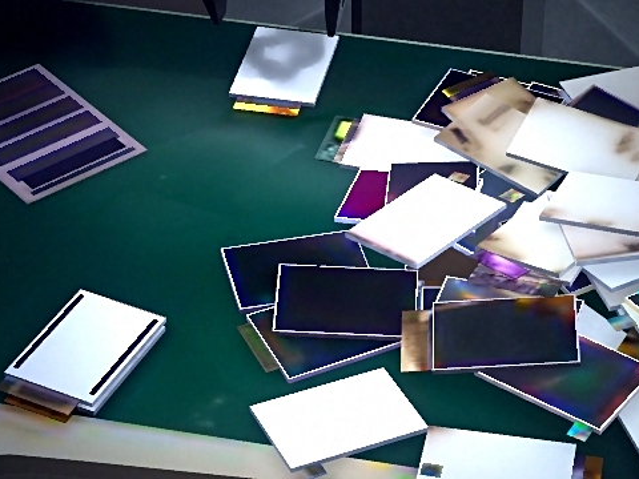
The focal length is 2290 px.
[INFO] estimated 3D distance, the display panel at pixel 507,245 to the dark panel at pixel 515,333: 2.2in
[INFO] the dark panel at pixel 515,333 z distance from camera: 39.1in
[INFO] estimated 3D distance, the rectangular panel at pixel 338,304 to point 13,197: 7.1in
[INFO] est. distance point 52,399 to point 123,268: 3.9in
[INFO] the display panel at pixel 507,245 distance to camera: 40.7in
